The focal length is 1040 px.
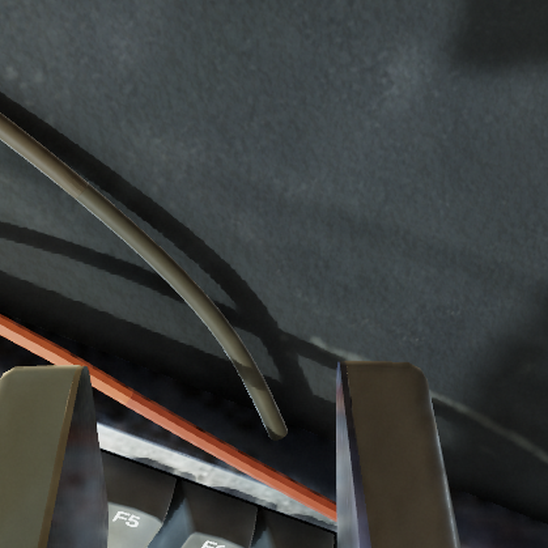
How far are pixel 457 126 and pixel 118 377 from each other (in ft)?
0.288

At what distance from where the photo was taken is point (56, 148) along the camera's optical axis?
20.4 cm

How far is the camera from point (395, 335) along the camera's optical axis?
235 millimetres

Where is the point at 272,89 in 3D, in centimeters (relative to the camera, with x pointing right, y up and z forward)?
(0.0, 3.6, 20.4)

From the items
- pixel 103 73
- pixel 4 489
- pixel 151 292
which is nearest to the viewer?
pixel 4 489

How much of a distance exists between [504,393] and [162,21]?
0.390ft

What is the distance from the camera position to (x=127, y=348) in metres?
0.227

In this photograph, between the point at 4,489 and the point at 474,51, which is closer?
the point at 4,489

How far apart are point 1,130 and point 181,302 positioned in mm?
54

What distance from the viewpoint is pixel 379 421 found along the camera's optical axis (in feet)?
0.251

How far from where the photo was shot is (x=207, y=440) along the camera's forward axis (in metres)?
0.202

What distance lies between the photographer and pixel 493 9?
0.203m

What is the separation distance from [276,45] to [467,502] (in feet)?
0.398

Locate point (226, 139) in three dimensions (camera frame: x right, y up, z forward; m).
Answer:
(-0.009, 0.027, 0.208)

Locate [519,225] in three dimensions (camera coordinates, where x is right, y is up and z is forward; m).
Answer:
(0.054, 0.011, 0.226)

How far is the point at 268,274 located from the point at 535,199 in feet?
0.196

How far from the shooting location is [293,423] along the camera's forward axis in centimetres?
24.2

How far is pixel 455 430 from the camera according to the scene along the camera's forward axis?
0.821 ft

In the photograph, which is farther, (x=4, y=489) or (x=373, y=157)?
(x=373, y=157)

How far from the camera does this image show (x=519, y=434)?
0.254 m

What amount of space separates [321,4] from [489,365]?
0.095 m

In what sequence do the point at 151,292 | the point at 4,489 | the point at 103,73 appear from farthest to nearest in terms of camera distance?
the point at 151,292 → the point at 103,73 → the point at 4,489

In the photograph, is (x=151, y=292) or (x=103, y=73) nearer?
(x=103, y=73)
